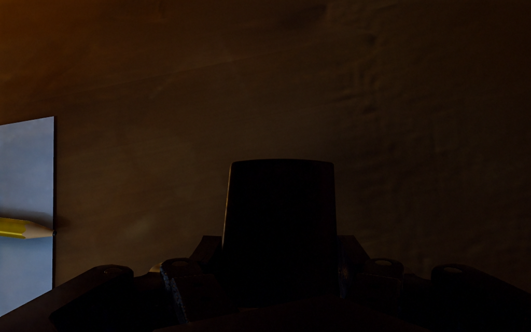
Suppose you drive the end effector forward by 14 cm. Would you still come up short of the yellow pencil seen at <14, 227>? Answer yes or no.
no
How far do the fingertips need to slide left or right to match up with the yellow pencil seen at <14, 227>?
left by 14 cm
